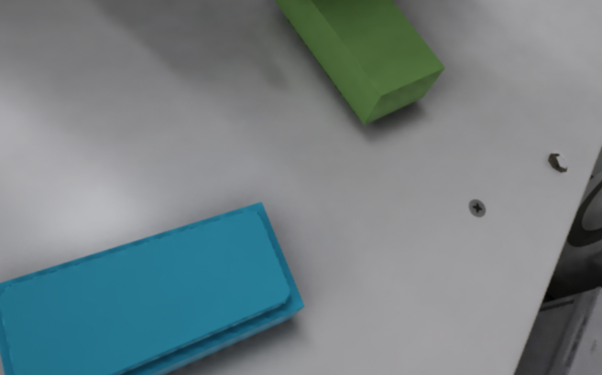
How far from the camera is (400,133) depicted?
0.17m

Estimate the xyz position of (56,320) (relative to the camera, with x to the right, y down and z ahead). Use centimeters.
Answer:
(-5.2, 2.9, 10.6)

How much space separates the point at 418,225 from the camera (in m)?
0.16

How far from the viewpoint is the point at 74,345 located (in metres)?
0.10

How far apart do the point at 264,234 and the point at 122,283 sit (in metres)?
0.04

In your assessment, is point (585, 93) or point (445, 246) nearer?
point (445, 246)

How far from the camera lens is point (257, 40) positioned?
0.18 m

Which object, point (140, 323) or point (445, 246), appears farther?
point (445, 246)

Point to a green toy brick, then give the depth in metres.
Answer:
(359, 37), 0.158 metres

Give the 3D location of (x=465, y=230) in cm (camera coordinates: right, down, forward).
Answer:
(6.2, 1.6, 16.2)

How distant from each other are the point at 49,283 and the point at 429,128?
0.14m

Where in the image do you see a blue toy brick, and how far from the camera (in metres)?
[231, 283], 0.115 metres

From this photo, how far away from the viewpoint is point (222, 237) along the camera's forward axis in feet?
0.39

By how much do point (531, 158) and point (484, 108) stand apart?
0.03 metres

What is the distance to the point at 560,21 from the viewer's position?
22.7 centimetres

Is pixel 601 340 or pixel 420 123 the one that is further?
pixel 601 340

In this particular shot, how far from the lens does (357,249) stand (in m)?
0.15

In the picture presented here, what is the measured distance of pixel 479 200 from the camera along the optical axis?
16.9 centimetres

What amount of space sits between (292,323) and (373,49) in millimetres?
96
